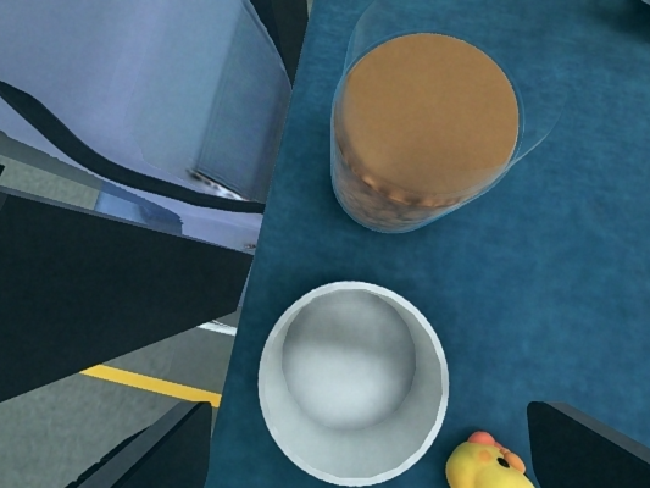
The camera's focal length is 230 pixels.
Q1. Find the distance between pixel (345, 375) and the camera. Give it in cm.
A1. 11.0 cm

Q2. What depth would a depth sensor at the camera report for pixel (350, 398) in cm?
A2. 10.8 cm

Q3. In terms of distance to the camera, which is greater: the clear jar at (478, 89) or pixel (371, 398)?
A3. Pixel (371, 398)

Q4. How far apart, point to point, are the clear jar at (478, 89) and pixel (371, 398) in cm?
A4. 13.3 cm

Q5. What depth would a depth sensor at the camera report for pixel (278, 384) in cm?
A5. 10.2 cm

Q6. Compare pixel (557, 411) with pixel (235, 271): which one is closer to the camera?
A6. Pixel (557, 411)

